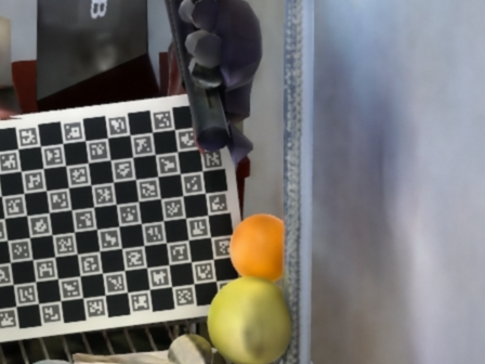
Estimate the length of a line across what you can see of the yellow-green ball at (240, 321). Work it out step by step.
True span ~ 7.4 cm
Endpoints: (207, 321), (291, 321)
Span in the image = 291 - 207 = 84 px
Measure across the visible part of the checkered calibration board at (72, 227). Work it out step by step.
True span ~ 20.2 cm
Endpoints: (58, 110), (86, 331)
Span in the image = sqrt((86 - 58)**2 + (331 - 110)**2) = 223 px
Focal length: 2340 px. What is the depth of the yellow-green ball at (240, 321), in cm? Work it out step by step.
Depth = focal length * true span / span in the image = 2340 * 7.4 / 84 = 206.1 cm
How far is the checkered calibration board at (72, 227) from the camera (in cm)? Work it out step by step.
Depth = focal length * true span / span in the image = 2340 * 20.2 / 223 = 212.0 cm
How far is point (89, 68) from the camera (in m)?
2.223
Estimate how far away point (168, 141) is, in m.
2.116
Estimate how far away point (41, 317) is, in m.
2.126
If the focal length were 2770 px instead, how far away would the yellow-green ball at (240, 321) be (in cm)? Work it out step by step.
Depth = focal length * true span / span in the image = 2770 * 7.4 / 84 = 244.0 cm
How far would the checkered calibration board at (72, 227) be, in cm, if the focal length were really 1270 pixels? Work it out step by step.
Depth = focal length * true span / span in the image = 1270 * 20.2 / 223 = 115.0 cm
